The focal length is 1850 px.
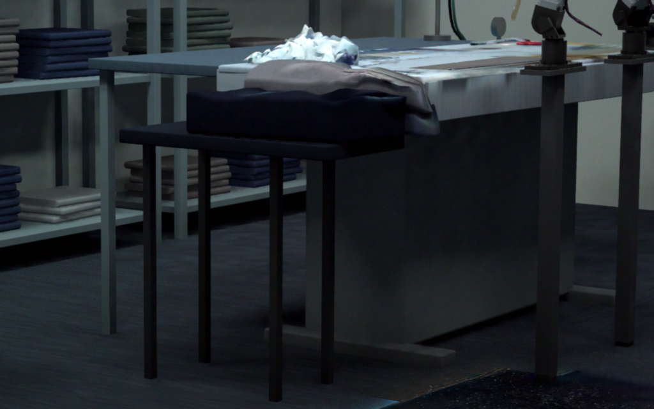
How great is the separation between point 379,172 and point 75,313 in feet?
3.691

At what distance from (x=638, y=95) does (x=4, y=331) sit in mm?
1877

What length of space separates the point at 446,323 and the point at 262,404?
852 mm

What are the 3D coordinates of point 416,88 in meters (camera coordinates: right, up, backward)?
(0.207, 0.270, -4.312)

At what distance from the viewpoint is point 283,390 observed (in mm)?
4559

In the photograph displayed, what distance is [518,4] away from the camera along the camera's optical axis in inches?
214.72

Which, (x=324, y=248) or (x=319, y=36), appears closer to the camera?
(x=324, y=248)

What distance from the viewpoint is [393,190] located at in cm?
488.1

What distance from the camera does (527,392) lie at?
4566 millimetres

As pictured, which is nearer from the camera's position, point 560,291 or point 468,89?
point 468,89

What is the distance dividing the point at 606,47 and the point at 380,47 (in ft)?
2.261

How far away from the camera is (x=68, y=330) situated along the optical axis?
5.240m

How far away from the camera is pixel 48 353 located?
4.949 meters

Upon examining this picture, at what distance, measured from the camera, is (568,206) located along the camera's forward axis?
565.2cm

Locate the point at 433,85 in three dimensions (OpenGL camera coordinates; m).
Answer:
(0.256, 0.285, -4.439)

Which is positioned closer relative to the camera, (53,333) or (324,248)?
(324,248)

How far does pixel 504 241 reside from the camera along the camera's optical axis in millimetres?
5337
